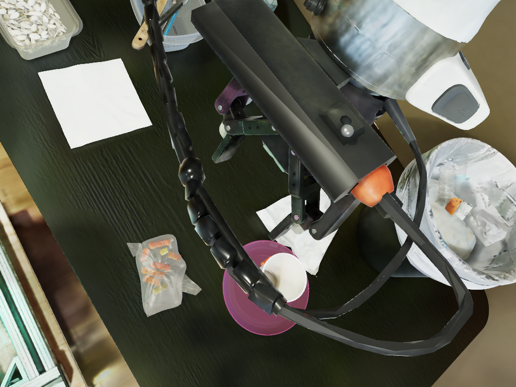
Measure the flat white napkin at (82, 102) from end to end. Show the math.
Actual span ≈ 16.5 cm
Endpoints: (54, 111), (133, 87)
Span in the image = √((133 − 54)² + (111 − 87)²) = 83 px
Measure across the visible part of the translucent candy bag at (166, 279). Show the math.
Actual span ≈ 13.5 cm
Endpoints: (156, 236), (174, 307)
Span in the image = √((174 − 156)² + (307 − 236)²) = 73 px
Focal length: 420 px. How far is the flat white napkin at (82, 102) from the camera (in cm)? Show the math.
Depth = focal length × actual span ÷ span in the image = 420 × 16.5 ÷ 83 = 83.5 cm
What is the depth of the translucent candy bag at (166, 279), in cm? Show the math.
Depth = focal length × actual span ÷ span in the image = 420 × 13.5 ÷ 73 = 77.7 cm
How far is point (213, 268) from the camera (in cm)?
83.6
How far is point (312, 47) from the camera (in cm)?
24.9
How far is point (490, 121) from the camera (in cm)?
87.1
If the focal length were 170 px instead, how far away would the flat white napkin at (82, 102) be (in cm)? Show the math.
Depth = focal length × actual span ÷ span in the image = 170 × 16.5 ÷ 83 = 33.8 cm
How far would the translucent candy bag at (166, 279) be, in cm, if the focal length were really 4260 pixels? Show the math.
Depth = focal length × actual span ÷ span in the image = 4260 × 13.5 ÷ 73 = 787.8 cm
